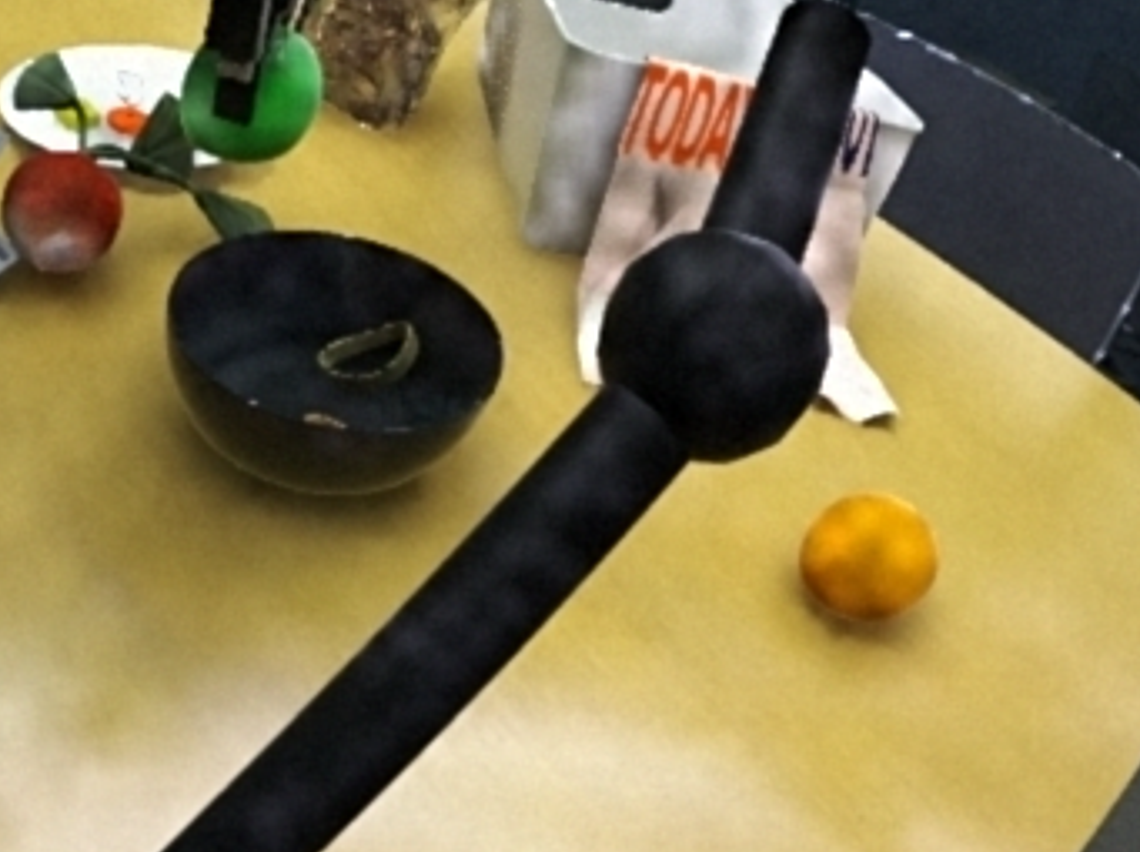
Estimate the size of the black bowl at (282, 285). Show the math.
Physical size: about 16.6 cm
Edge pixels: (171, 362), (504, 362)
Size in the image = 504 - 171 = 333 px
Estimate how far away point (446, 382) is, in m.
0.59
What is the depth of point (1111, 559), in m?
0.62
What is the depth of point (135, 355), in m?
0.58
